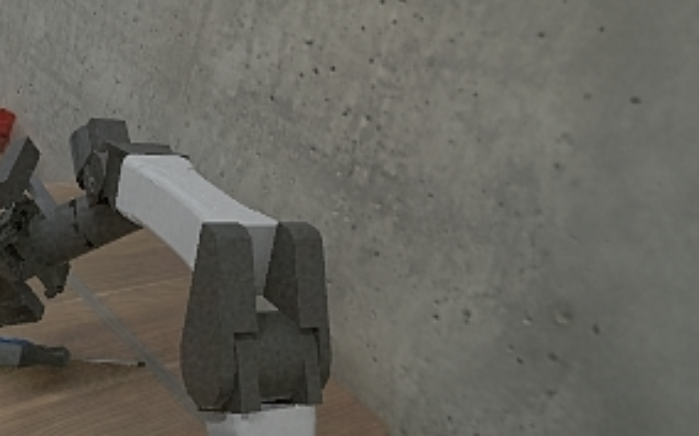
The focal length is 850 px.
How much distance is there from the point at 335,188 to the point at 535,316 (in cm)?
31.0

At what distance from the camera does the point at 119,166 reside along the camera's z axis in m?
0.742

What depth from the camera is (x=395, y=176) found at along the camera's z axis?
3.650 ft

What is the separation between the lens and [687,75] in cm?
87.6

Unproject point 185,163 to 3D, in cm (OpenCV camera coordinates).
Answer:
(-14.6, -4.7, 74.9)

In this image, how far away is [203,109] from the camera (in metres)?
1.341

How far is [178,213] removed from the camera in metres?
0.670

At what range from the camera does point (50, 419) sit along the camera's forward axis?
952 mm

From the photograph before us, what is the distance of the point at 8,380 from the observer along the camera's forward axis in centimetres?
98.4

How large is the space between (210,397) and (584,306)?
1.687 ft

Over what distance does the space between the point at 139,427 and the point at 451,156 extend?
0.486 metres

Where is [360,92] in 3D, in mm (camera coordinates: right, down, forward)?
(13, -166, 1131)

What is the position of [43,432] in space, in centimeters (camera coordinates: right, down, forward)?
(-33.9, 23.8, 93.2)

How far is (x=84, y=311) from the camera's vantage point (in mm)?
1158

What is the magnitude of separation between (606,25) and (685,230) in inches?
8.45

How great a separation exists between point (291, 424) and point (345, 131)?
0.610 m

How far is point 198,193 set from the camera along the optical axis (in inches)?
26.47
